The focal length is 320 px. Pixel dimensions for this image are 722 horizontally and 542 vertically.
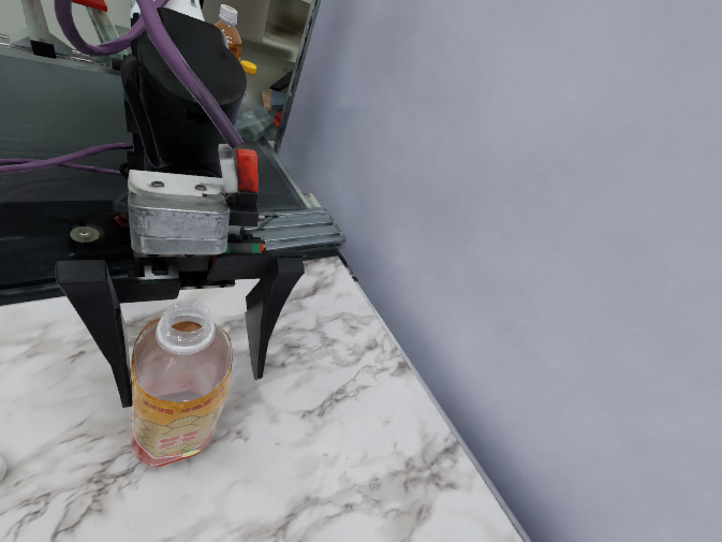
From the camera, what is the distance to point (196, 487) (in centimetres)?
28.4

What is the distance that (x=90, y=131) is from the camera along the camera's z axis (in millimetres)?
522

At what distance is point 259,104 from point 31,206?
0.58 metres

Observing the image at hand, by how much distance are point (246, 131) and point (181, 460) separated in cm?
62.1

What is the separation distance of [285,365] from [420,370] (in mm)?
238

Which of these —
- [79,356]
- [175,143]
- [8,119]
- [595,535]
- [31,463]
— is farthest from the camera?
[8,119]

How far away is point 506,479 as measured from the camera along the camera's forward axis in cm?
43.5

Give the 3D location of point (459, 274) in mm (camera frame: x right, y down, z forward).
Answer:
(137, 5, 444)

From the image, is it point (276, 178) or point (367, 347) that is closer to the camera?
point (367, 347)

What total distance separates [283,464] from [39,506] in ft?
0.62

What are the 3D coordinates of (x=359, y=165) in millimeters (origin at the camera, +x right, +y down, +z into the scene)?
(-2, -182, 563)

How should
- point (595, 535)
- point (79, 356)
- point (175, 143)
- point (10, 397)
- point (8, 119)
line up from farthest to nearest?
point (8, 119) > point (595, 535) > point (79, 356) > point (10, 397) > point (175, 143)

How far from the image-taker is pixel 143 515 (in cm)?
25.8

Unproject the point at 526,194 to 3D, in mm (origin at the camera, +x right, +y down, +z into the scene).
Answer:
(187, -85, 364)

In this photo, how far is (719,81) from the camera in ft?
0.82

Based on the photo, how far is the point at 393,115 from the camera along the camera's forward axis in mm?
491

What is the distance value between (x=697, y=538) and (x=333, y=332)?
42.4cm

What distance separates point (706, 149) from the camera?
0.26 metres

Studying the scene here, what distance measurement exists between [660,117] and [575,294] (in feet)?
0.56

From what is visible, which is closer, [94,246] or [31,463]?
[31,463]

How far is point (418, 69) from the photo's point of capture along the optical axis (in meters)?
0.45

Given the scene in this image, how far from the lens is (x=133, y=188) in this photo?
0.15 meters
